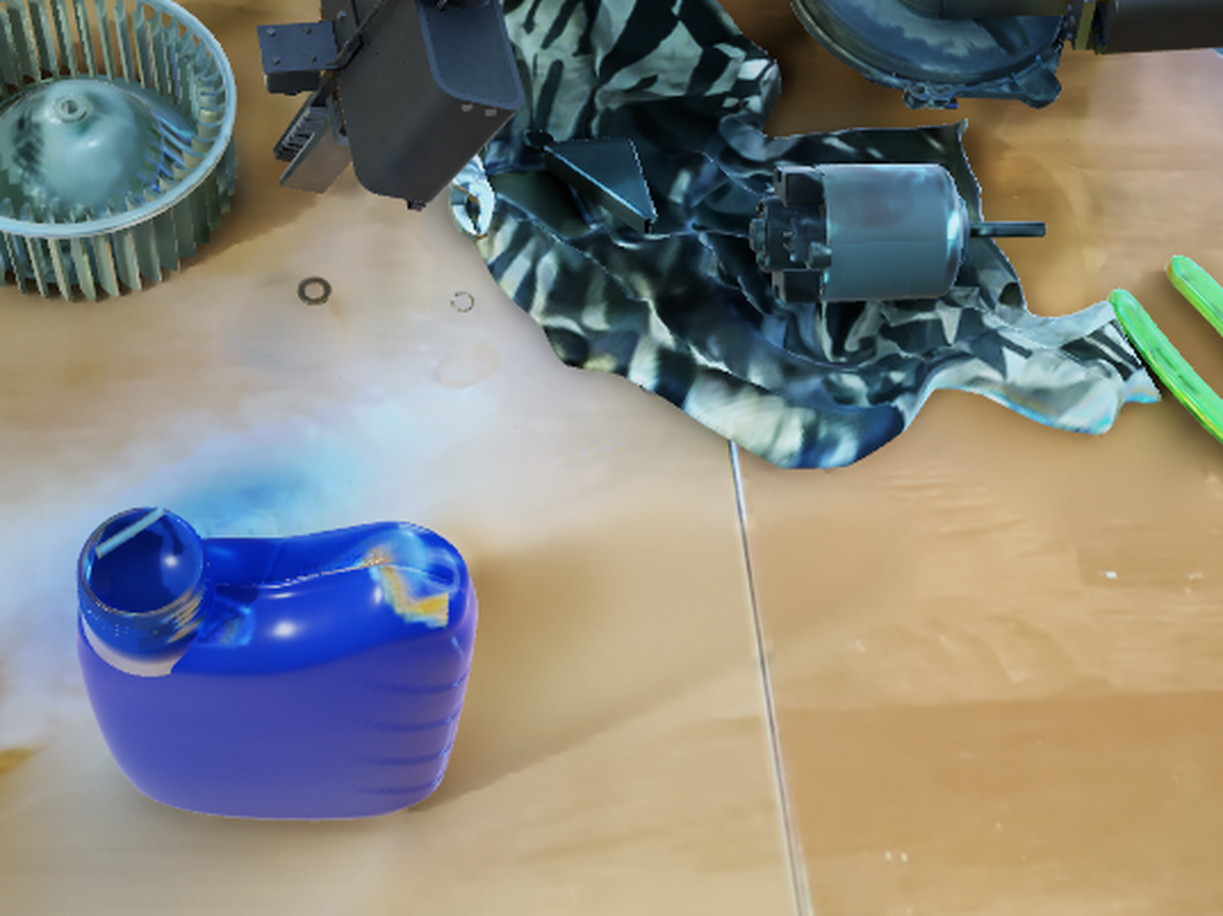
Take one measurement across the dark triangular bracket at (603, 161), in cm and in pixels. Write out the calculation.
Physical span ≈ 3.5 cm
Endpoints: (582, 193), (621, 136)
Apparent span = √((621 − 582)² + (193 − 136)²) = 69 px
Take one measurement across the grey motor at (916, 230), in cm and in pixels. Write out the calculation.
Physical span ≈ 14.9 cm
Endpoints: (749, 236), (1044, 226)
Apparent span = √((1044 − 749)² + (236 − 226)²) = 295 px
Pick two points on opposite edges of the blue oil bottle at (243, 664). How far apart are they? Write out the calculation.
Physical span ≈ 12.8 cm
Endpoints: (77, 654), (466, 679)
Apparent span = √((466 − 77)² + (679 − 654)²) = 390 px
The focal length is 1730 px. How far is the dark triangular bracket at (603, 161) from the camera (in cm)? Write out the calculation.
Distance from the camera = focal length × physical span / apparent span = 1730 × 3.5 / 69 = 87.8 cm
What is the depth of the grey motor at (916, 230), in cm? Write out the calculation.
Distance from the camera = focal length × physical span / apparent span = 1730 × 14.9 / 295 = 87.4 cm
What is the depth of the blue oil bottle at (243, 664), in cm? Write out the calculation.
Distance from the camera = focal length × physical span / apparent span = 1730 × 12.8 / 390 = 56.8 cm
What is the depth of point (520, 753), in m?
0.734
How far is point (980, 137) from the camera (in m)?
0.955
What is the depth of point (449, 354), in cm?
83.3
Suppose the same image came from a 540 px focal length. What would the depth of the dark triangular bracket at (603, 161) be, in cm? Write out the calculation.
Distance from the camera = focal length × physical span / apparent span = 540 × 3.5 / 69 = 27.4 cm
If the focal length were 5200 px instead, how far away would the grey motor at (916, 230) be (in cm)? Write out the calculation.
Distance from the camera = focal length × physical span / apparent span = 5200 × 14.9 / 295 = 262.6 cm
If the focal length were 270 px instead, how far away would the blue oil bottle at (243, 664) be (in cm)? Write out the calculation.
Distance from the camera = focal length × physical span / apparent span = 270 × 12.8 / 390 = 8.9 cm
